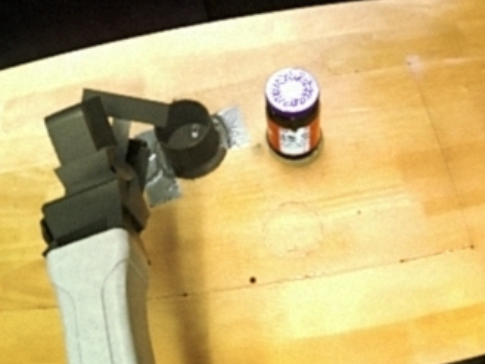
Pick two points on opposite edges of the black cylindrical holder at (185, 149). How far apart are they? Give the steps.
True size ≈ 7.5 cm
Edges: (163, 151), (213, 126)
Size in the image = √((213 − 163)² + (151 − 126)²) = 56 px
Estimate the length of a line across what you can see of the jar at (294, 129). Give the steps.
True size ≈ 6.6 cm
Edges: (268, 131), (319, 128)
Size in the image = √((319 − 268)² + (131 − 128)²) = 51 px
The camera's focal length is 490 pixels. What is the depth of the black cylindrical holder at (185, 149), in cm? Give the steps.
Depth = focal length × true size / size in the image = 490 × 7.5 / 56 = 65.6 cm
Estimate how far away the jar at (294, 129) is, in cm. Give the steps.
Depth = focal length × true size / size in the image = 490 × 6.6 / 51 = 63.4 cm
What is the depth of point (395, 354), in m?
0.558
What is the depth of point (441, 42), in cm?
73.7
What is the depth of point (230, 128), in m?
0.714
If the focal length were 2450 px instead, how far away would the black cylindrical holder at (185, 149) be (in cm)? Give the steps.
Depth = focal length × true size / size in the image = 2450 × 7.5 / 56 = 328.1 cm
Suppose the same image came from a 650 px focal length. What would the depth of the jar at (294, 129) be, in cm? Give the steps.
Depth = focal length × true size / size in the image = 650 × 6.6 / 51 = 84.1 cm
